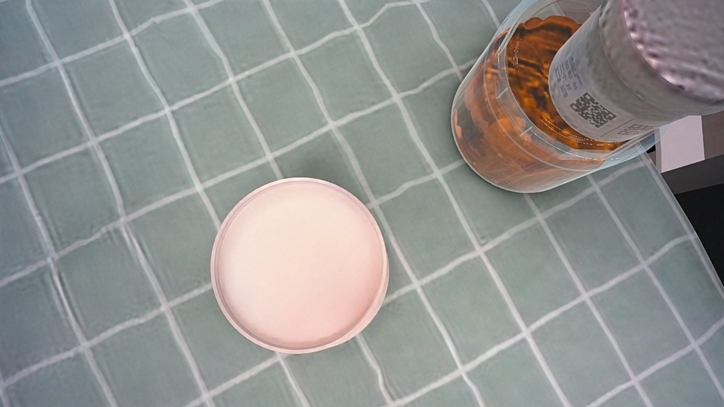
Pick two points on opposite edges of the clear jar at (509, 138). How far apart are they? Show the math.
True size ≈ 7.1 cm
Edges: (461, 82), (551, 188)
Size in pixels = √((551 − 461)² + (188 − 82)²) = 139 px
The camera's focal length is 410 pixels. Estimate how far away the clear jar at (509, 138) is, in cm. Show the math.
Distance from the camera = focal length × true size / size in pixels = 410 × 7.1 / 139 = 20.9 cm
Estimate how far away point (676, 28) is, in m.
0.118
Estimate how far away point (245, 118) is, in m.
0.222
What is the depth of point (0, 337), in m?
0.193
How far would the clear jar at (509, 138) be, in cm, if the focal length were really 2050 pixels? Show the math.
Distance from the camera = focal length × true size / size in pixels = 2050 × 7.1 / 139 = 104.7 cm
